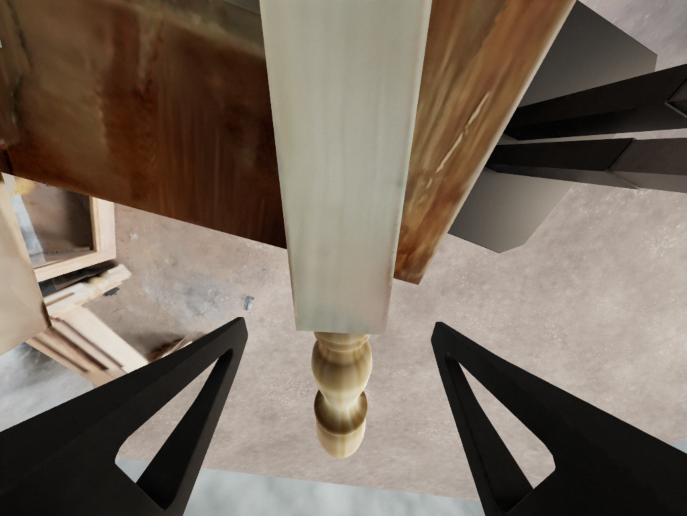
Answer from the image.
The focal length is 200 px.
Next: the pale furniture leg seen at <326, 109> or the spot at pixel <480, 242>, which is closer to the camera?
Answer: The pale furniture leg seen at <326, 109>.
what depth is the spot at pixel <190, 445> at
In centimeters, please.
Answer: Around 7.5cm.
Tell me whether the spot at pixel <306, 160> is closer to the camera than the spot at pixel <333, 419>. Return a boolean.
Answer: True
Depth reading at the spot at pixel <15, 312>? In centimeters, please.
Answer: Around 18.5cm.
